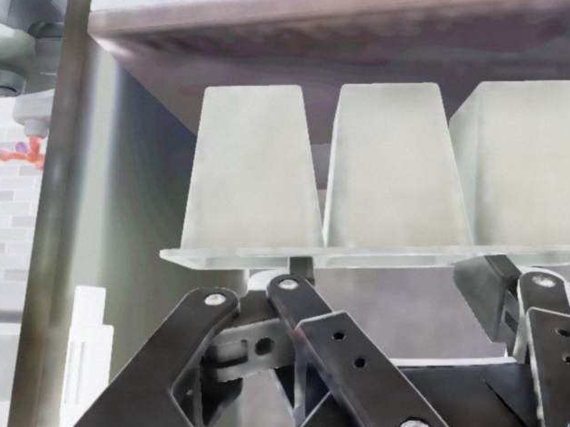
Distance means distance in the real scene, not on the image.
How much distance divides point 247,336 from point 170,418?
3.8 centimetres

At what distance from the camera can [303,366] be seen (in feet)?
0.325

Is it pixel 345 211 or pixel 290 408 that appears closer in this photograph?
pixel 290 408

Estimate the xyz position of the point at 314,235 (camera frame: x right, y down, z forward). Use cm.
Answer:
(0.9, 0.6, 13.7)

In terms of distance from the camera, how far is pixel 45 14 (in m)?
0.337

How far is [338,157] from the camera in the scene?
0.472 ft

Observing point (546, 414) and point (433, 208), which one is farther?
point (433, 208)

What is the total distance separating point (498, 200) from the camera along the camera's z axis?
138 millimetres

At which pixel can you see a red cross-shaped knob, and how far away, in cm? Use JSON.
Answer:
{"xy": [34, 157], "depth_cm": 44.9}

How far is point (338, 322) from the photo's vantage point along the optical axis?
0.097 metres

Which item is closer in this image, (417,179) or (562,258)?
(417,179)

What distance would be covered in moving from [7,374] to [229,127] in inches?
7.58

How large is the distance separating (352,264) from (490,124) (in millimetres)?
66

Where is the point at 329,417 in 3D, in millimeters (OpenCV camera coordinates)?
(8, 35, 83)

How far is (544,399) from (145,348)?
0.073 meters

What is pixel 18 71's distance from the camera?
335mm

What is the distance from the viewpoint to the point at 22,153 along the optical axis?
42.7 cm

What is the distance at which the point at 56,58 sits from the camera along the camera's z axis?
32.4cm
